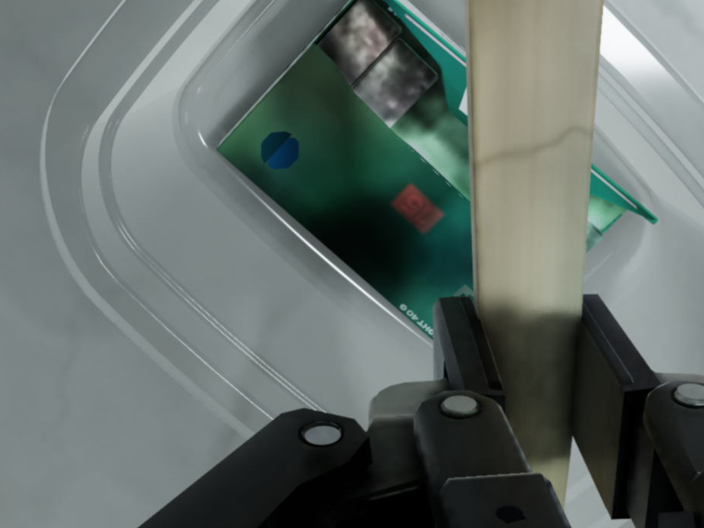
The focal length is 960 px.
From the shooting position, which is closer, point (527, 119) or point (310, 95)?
point (527, 119)

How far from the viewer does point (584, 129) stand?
5.61 inches

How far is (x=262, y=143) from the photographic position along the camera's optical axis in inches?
9.42

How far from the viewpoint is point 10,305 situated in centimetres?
27.1

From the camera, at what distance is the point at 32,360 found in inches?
10.91

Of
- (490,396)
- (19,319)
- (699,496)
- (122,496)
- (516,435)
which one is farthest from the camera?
(122,496)

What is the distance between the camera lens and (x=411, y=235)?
247mm

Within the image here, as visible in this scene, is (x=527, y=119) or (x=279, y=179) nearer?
(x=527, y=119)

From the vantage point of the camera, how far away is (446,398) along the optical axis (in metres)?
0.13

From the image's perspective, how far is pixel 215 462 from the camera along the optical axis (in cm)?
28.9

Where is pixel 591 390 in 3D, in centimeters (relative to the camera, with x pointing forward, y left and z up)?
(14.9, -3.8, -2.0)

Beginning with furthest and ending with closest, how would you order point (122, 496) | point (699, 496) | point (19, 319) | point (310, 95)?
point (122, 496), point (19, 319), point (310, 95), point (699, 496)

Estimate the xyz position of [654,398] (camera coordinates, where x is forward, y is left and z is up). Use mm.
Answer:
(124, -40, -18)

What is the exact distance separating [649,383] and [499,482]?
4.3cm

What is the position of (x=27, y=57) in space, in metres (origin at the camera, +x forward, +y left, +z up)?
(0.246, 0.083, 0.053)

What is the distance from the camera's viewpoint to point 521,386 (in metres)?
0.16

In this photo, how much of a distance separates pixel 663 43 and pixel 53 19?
0.15m

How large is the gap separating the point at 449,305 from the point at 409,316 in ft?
0.31

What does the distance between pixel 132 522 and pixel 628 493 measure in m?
0.20

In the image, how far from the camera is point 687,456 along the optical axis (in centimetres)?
11.1

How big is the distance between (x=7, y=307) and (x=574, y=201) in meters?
0.18

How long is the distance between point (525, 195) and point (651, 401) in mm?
38

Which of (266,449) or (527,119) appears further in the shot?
(527,119)
